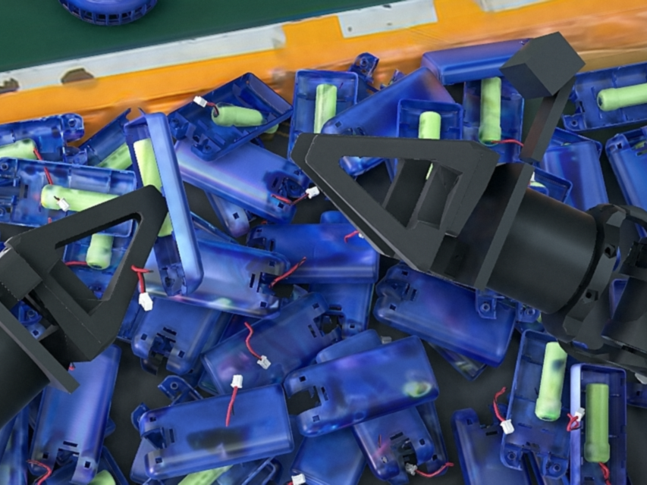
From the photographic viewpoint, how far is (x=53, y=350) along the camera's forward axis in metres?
0.633

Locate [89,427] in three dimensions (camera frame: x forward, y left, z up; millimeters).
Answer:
(801, 145, -115)

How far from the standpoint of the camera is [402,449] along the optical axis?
2.710 feet

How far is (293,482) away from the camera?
2.608ft

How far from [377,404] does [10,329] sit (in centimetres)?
28.8

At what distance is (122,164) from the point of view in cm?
87.1

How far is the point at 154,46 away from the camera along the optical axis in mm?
893

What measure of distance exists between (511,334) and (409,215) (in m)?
0.180

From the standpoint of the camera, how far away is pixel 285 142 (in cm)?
90.1

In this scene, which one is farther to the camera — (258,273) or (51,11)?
(51,11)

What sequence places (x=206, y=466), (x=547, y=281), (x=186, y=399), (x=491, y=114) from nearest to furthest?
(x=547, y=281)
(x=206, y=466)
(x=186, y=399)
(x=491, y=114)

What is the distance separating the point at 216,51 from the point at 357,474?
30.6cm

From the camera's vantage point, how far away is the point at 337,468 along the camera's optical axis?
80.1 centimetres

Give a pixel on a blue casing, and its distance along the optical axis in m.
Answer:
(465, 369), 0.846 m

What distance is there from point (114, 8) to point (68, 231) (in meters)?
0.303

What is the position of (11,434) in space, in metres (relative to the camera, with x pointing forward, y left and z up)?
(0.789, 0.190, -0.117)

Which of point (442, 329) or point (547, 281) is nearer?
point (547, 281)

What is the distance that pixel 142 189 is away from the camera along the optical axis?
0.633 meters
